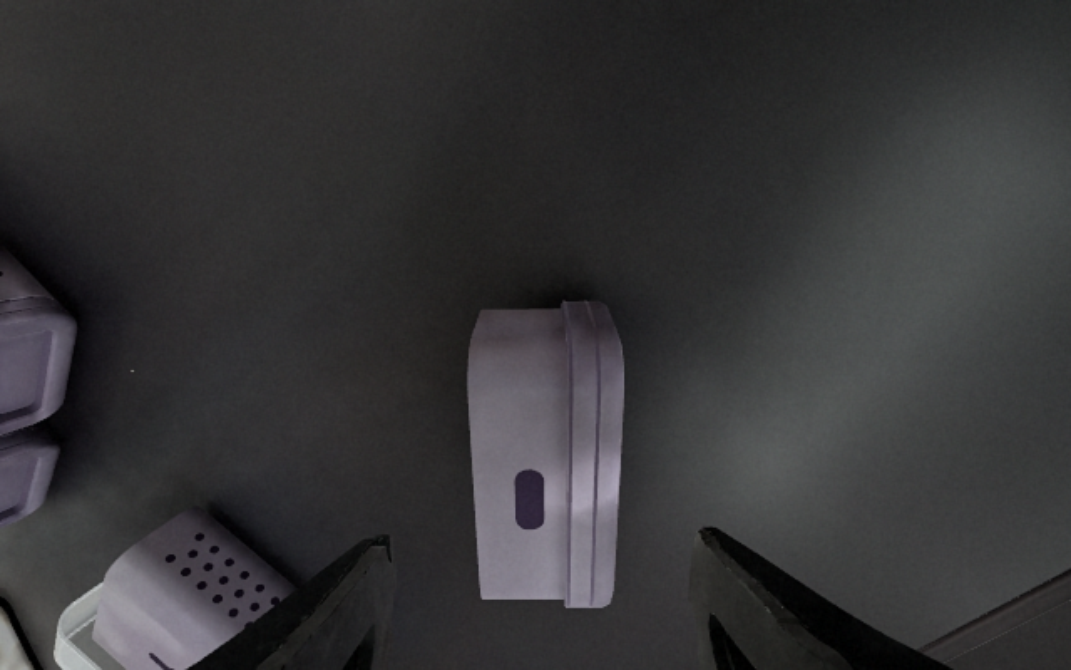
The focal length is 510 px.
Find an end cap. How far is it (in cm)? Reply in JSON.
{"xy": [521, 399], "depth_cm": 10.5}
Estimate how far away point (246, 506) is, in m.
0.23
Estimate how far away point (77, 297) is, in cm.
22.0
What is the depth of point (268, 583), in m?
0.22
